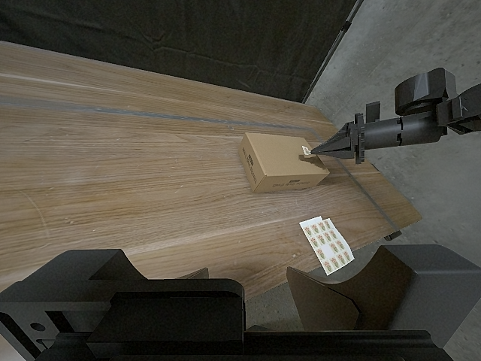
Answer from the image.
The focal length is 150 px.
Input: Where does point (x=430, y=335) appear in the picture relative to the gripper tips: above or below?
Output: below
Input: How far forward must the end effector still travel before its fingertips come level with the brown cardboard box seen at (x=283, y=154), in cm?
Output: about 28.1 centimeters
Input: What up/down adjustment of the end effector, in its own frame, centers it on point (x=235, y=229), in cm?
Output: down by 6.6 centimeters
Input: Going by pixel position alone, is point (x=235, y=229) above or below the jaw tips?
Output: above
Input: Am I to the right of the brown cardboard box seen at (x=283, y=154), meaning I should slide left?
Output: no
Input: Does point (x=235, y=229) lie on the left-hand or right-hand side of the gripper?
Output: left
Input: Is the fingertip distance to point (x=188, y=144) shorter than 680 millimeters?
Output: yes
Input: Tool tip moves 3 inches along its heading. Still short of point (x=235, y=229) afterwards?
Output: yes
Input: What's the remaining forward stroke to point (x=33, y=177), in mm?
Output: about 123 millimeters
